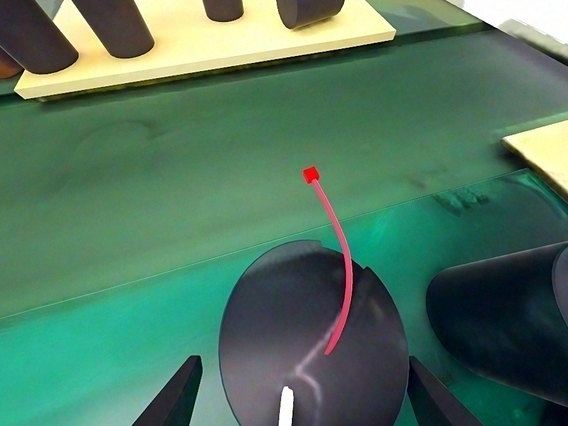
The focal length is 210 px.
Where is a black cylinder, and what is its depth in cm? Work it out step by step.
Location: (344, 338)
Edges: (218, 366), (396, 306)
Apparent span = √((396 − 218)² + (366 − 306)²) = 188 px
Physical span ≈ 7.5 cm
Distance from the camera = focal length × physical span ÷ apparent span = 210 × 7.5 ÷ 188 = 8.4 cm
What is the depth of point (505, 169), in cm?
26.7
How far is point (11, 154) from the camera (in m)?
0.280
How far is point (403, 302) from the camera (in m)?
0.176
